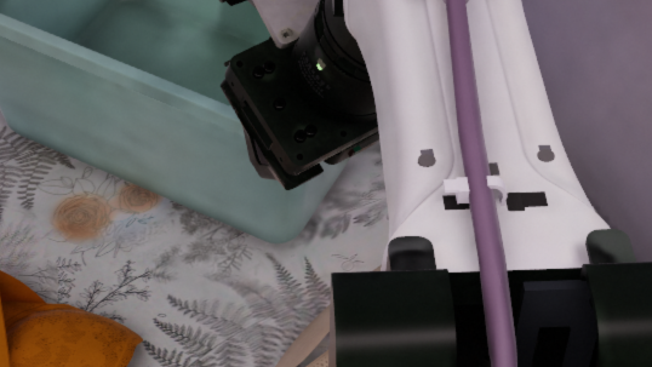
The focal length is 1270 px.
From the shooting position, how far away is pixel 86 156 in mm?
907

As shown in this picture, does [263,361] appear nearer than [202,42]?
Yes

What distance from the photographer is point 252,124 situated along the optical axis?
0.63 metres

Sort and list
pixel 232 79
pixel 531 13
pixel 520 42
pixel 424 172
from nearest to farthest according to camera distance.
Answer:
pixel 424 172
pixel 520 42
pixel 232 79
pixel 531 13

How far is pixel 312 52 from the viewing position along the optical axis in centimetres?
58.9

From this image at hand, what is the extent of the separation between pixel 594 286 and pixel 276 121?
317 millimetres

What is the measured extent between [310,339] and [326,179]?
13.0 centimetres

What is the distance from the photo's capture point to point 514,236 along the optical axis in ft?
1.07

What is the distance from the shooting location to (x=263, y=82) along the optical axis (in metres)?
0.62

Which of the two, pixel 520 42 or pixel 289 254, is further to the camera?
pixel 289 254

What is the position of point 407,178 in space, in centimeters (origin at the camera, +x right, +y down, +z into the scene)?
(2.2, -0.1, 34.8)

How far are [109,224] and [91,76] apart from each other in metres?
0.12

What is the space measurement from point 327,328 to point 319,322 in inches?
1.07

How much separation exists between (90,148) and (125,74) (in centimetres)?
13.2

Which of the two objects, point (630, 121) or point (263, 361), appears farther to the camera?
point (630, 121)

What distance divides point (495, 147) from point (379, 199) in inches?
21.89

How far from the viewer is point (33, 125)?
2.982ft

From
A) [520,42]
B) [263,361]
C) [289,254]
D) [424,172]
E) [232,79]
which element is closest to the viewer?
[424,172]

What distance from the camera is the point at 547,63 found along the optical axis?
3.163ft

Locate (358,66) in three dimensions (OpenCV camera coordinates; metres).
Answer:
(0.014, -0.053, 0.567)

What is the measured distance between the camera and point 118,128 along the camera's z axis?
851 mm

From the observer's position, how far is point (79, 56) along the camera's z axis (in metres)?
0.79

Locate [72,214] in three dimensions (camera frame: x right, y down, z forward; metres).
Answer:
(-0.177, 0.022, 0.892)
